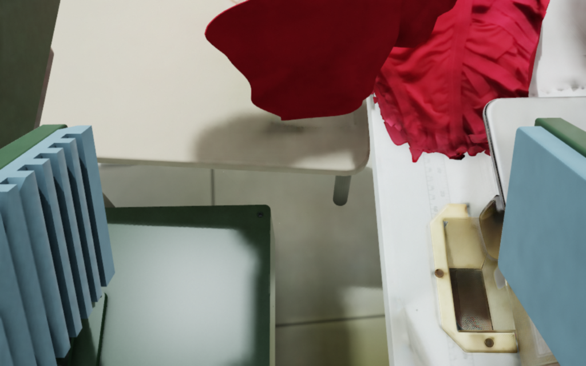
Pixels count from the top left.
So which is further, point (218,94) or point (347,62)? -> point (218,94)
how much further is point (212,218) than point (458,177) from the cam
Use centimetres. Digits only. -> 53.9
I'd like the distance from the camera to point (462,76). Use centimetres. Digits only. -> 51.6
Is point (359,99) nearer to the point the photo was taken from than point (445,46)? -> yes
